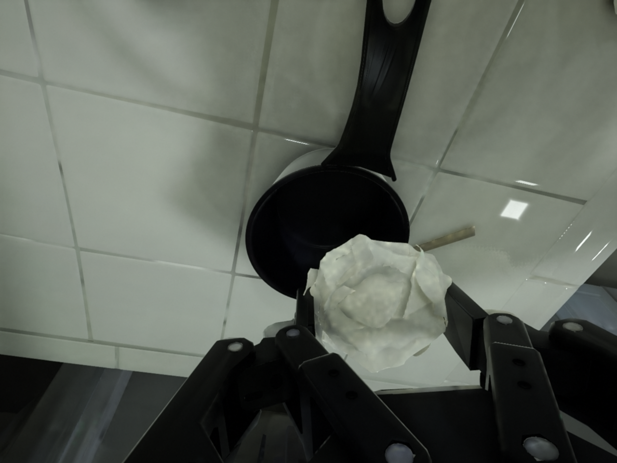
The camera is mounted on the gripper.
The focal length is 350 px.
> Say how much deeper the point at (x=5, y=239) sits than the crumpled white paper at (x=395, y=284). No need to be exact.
roughly 11 cm
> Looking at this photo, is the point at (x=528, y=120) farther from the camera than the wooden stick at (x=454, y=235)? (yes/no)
no
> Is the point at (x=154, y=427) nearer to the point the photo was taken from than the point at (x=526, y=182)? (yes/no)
yes
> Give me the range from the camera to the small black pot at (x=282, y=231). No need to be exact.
roughly 24 cm
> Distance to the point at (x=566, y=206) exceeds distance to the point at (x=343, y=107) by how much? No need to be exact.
roughly 4 cm
